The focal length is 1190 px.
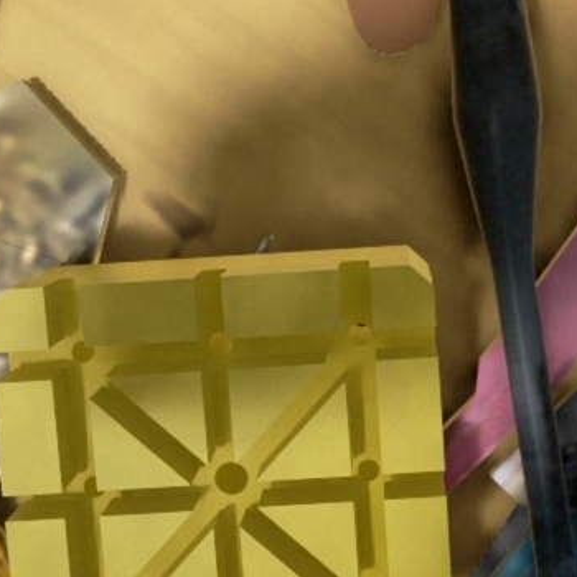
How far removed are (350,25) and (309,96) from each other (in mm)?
12

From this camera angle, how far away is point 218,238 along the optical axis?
0.183 m

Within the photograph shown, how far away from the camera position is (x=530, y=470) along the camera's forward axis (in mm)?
169

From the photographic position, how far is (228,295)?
0.504 ft

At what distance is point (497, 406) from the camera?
175 millimetres

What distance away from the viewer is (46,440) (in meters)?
0.158

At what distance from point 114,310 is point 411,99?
0.185ft

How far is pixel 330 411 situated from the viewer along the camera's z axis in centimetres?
15.5

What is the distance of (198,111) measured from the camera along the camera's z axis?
181 mm

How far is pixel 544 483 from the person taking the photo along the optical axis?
0.552 feet

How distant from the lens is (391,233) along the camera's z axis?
181 mm

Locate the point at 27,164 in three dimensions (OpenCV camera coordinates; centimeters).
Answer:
(-3.9, -1.9, 17.9)

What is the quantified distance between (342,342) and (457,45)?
44 millimetres

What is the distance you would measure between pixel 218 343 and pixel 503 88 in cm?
5.3

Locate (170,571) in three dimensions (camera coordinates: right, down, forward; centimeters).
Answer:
(-1.6, 3.8, 16.3)

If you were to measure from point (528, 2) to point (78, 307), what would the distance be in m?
0.079

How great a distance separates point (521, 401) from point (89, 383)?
6.0cm

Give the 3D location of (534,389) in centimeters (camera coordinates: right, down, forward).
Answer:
(3.5, 1.4, 16.7)
